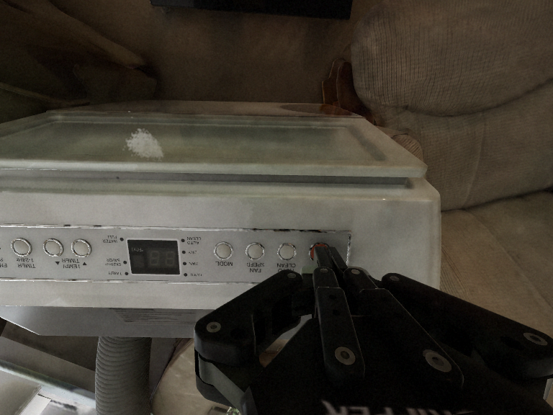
Depth to pixel 1,99, please.
A: 11 in B: 3 in C: 5 in
A
At what distance from the camera does pixel 402,78 appear?
A: 17 in B: 26 in C: 11 in
A
farther from camera: pixel 281,179 or pixel 290,279?
A: pixel 281,179 B: pixel 290,279
A
Okay, how far behind pixel 19,174 does pixel 473,253 sit?
A: 7 in B: 4 in C: 12 in
C
If I'm looking through this camera, how far away is pixel 27,52?
A: 33 in B: 15 in
B
Could you tell me how far apart pixel 1,99 and pixel 281,179 really are?
A: 15 in B: 7 in
A
